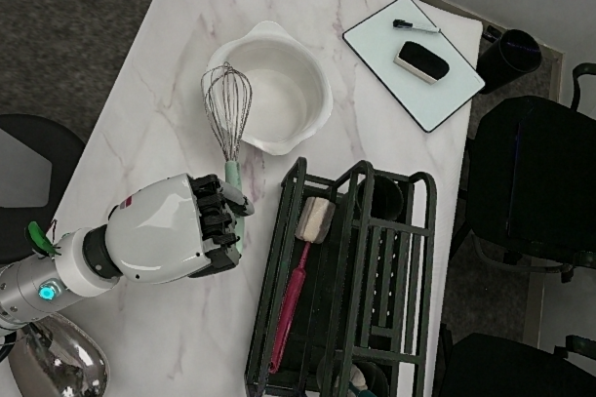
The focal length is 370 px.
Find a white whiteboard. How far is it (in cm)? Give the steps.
Location: (459, 81)
Endpoints: (373, 13), (457, 110)
Span in pixels = sqrt((457 - 373)**2 + (110 - 13)**2) = 128 px
Actual span ~ 29.6 cm
Distance from the camera = focal length * actual span / span in pixels = 370 * 29.6 / 128 = 85.6 cm
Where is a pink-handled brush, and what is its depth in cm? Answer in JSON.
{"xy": [311, 218], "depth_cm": 57.2}
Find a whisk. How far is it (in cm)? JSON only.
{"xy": [234, 178], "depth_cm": 45.1}
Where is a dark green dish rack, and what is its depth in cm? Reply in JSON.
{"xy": [323, 321], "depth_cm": 64.8}
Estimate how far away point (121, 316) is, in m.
0.592
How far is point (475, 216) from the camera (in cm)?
108.1
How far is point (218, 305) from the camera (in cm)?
62.8
